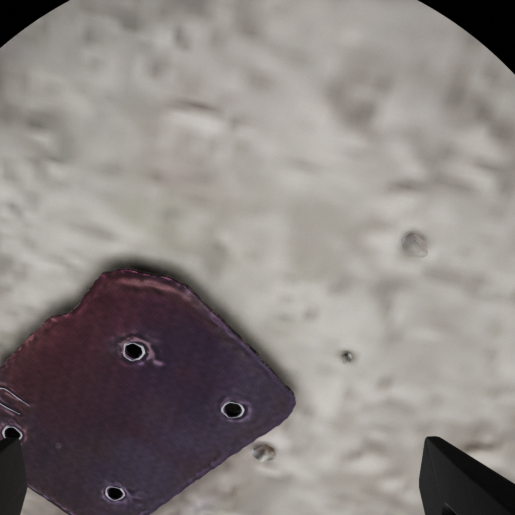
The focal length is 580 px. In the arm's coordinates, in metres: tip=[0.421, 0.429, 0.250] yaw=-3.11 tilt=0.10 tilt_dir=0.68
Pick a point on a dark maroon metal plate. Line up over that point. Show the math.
Dark maroon metal plate: pixel (175, 410)
Going straight down, the gripper lands at: (266, 179)
Offset right in the picture: about -0.056 m
Offset up in the picture: about -0.154 m
Picture right, in the arm's axes = (cos(yaw), sin(yaw)) = (cos(-3.11), sin(-3.11)) = (-1.000, -0.032)
Picture up, in the arm's axes = (-sin(yaw), cos(yaw)) = (0.032, -1.000)
Move = offset right * picture right + offset up * picture up = -0.056 * (-1.000, -0.032) + (-0.154) * (0.032, -1.000) = (0.051, 0.156) m
Goal = tip + move = (0.421, 0.429) + (0.051, 0.156) = (0.472, 0.585) m
Length of the move = sqrt(0.051^2 + 0.156^2) = 0.164 m
Lined up before moving (within 0.02 m)? 0.164 >= 0.02, so no
